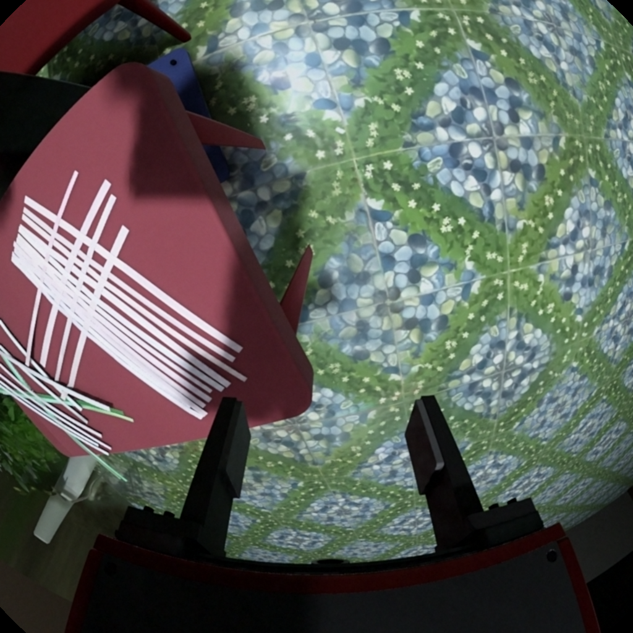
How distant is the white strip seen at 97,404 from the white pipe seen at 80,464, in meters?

Approximately 1.321 m

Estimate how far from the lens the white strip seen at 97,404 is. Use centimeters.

Approximately 33.9 cm

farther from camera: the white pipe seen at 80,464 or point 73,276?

The white pipe seen at 80,464

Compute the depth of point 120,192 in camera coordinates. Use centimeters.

Approximately 22.5 cm

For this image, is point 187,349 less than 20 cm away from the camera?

No

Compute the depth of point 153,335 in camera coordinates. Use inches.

Approximately 11.7 in

